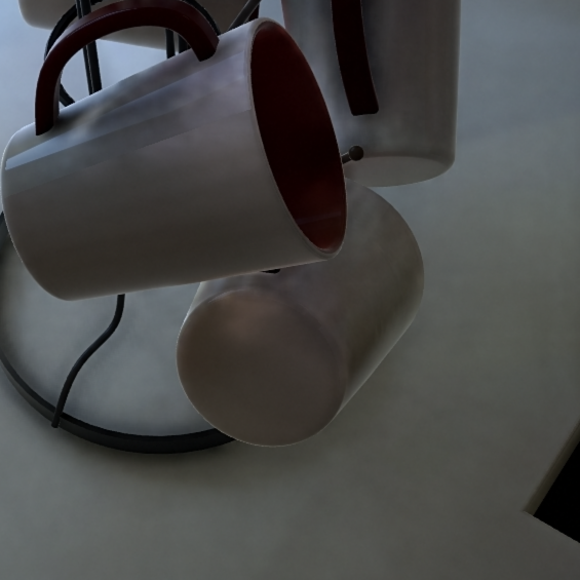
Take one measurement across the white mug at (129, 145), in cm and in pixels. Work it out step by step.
Actual size ~ 12.7 cm
Edge pixels: (1, 167), (328, 112)
Size in pixels = sqrt((328 - 1)**2 + (167 - 112)**2) = 332 px
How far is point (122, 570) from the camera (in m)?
0.848
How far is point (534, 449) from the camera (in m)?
0.866
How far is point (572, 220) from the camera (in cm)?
93.0
